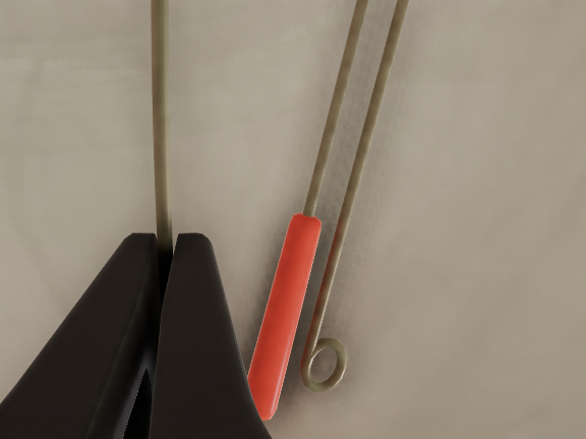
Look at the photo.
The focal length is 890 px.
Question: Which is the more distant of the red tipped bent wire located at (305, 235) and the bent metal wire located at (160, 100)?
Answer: The red tipped bent wire

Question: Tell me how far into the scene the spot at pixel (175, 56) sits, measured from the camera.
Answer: ~0.15m

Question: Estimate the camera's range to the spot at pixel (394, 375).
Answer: ~0.15m

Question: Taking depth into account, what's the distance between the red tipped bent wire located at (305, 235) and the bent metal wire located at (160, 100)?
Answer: ~0.05m

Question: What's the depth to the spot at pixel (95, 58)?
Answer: ~0.15m

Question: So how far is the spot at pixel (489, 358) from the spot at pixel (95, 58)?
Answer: ~0.08m

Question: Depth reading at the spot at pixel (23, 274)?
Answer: ~0.14m

